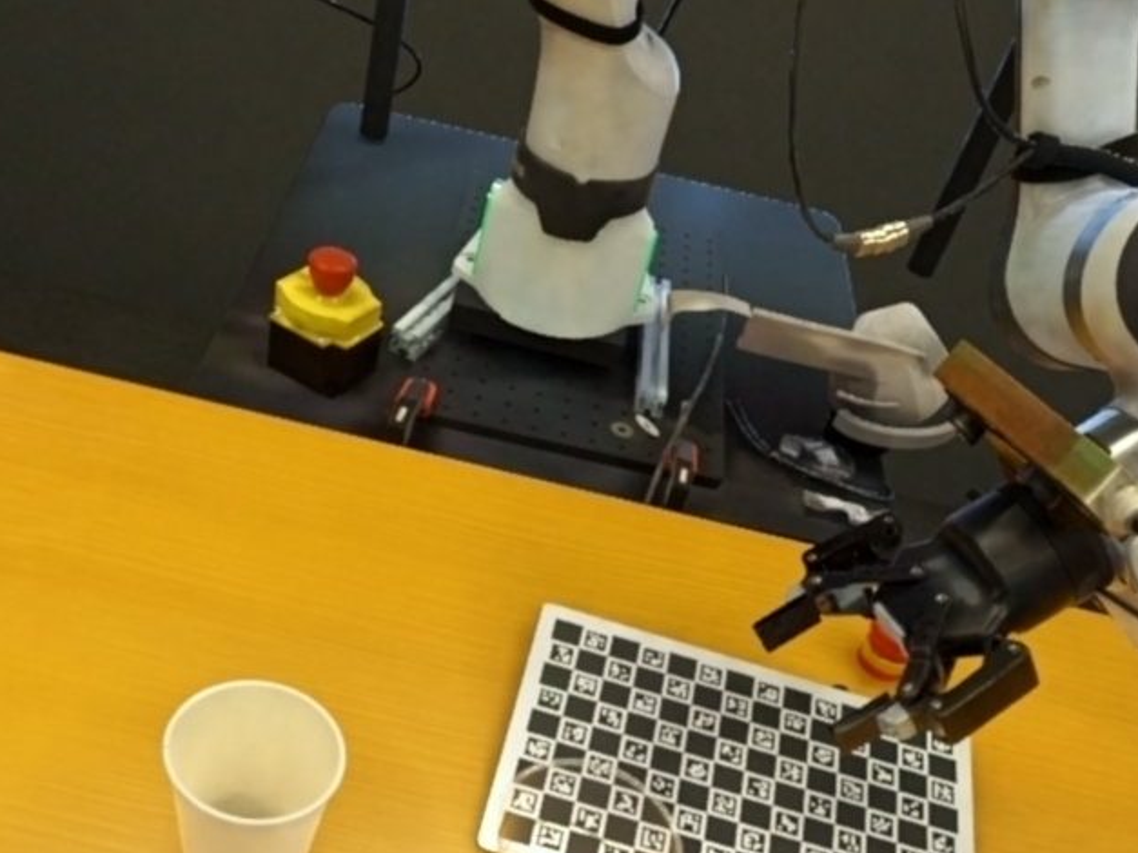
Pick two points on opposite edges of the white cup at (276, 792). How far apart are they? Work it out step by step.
Real size: about 8.2 cm
Edge pixels: (178, 813), (340, 780)
Size in pixels = sqrt((340 - 178)^2 + (813 - 780)^2) = 165 px
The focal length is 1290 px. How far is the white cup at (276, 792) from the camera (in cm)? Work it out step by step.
Distance from the camera = focal length * real size / size in pixels = 1290 * 8.2 / 165 = 64.1 cm
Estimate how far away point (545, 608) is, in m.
0.88
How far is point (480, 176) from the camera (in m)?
1.40
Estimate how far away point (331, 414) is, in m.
1.07
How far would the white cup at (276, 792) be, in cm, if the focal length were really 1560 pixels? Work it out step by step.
Distance from the camera = focal length * real size / size in pixels = 1560 * 8.2 / 165 = 77.5 cm
